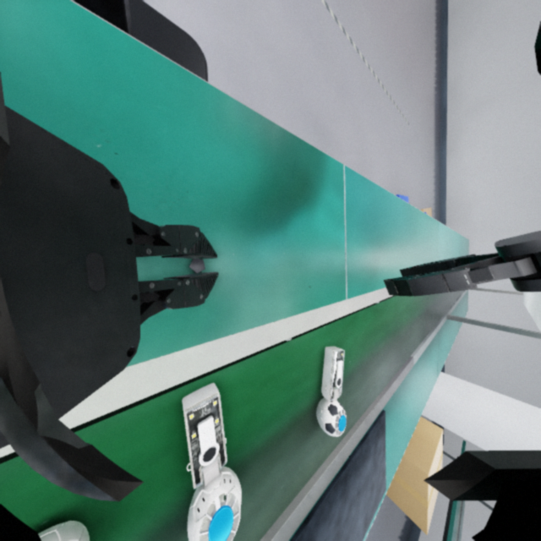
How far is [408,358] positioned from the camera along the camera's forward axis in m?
0.770

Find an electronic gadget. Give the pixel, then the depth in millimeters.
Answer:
(327, 413), 335 millimeters

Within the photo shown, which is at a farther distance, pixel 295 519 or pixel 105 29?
pixel 295 519

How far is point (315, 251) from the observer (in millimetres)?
340

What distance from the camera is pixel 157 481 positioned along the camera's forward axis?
0.193 metres

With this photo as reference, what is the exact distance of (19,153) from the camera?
0.039 m

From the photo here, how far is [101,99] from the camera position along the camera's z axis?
0.502ft

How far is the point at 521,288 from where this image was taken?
17.4cm

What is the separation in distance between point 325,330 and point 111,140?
464 millimetres

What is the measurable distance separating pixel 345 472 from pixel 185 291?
0.633 meters

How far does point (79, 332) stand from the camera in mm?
49

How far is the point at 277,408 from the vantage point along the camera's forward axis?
300mm

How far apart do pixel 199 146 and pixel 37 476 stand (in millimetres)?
371

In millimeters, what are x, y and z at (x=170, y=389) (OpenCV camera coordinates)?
(-127, 150, 199)

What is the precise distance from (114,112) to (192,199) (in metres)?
0.099

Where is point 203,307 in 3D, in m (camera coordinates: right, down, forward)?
(-0.090, 0.049, 0.209)

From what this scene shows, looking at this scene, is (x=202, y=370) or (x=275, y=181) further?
(x=275, y=181)

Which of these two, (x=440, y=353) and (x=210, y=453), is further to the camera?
(x=440, y=353)
